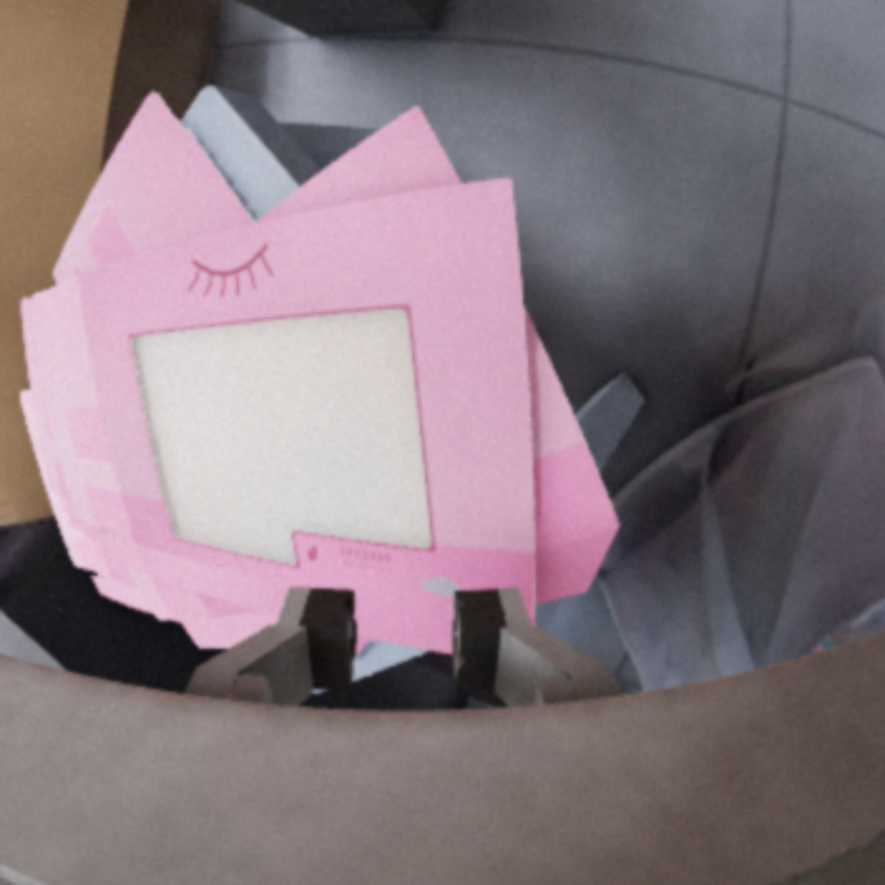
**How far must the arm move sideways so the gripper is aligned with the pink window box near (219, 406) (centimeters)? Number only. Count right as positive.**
-8.2

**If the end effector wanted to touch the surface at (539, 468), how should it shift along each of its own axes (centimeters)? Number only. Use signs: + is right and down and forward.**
4.7, -1.0, 6.8

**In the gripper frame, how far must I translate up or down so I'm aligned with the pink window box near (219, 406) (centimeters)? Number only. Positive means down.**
-1.9

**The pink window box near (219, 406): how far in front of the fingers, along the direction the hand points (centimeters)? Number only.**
11.9

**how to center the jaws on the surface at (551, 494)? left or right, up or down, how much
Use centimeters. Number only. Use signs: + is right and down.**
5.1, -0.1

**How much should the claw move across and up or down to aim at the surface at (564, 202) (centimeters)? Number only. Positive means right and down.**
13.4, -13.9

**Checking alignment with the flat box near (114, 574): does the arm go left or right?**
left

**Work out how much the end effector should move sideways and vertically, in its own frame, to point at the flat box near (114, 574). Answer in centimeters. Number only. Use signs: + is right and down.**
-22.5, 14.0

